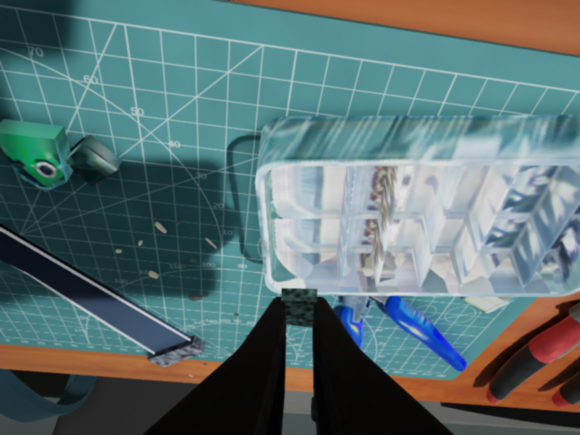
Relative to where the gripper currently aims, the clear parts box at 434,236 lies 1.9 inches right and 0.2 inches up.
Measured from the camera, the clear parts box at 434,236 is 5.9 inches away.
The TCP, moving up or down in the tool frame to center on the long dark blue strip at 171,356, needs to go 4.5 inches down.
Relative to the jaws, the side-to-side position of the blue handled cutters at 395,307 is 1.9 inches right.
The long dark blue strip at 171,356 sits 9.8 inches from the camera.
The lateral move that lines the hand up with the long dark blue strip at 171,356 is 3.1 inches left.
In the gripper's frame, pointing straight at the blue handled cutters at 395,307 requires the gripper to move down.
